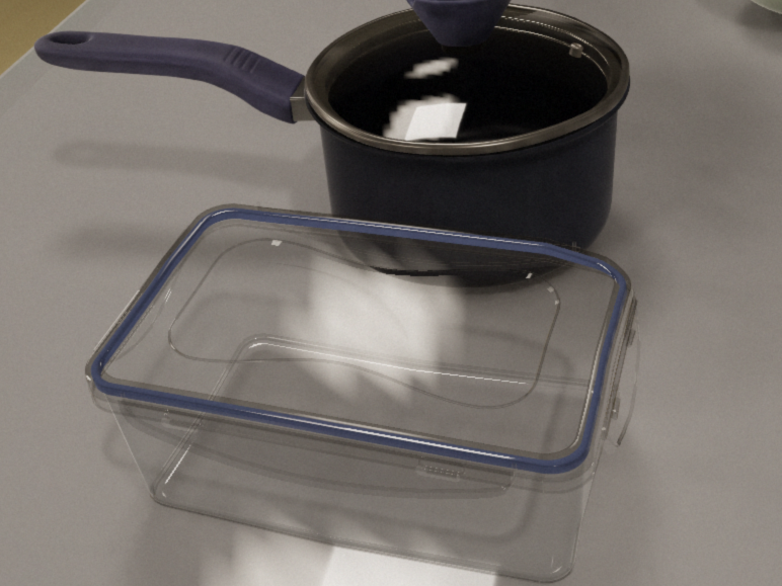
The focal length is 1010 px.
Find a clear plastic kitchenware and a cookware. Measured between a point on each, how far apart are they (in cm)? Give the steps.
Clear plastic kitchenware: at (348, 312), depth ≈ 40.1 cm
Cookware: at (457, 44), depth ≈ 50.0 cm
Gap across the image ≈ 14.5 cm
Depth gap = 50.0 - 40.1 = 9.9 cm
Total distance = sqrt(gap across the image^2 + depth gap^2) = sqrt(14.5^2 + 9.9^2) = 17.6 cm
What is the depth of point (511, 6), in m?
0.576
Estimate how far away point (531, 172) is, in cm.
47.5
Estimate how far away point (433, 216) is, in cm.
49.2
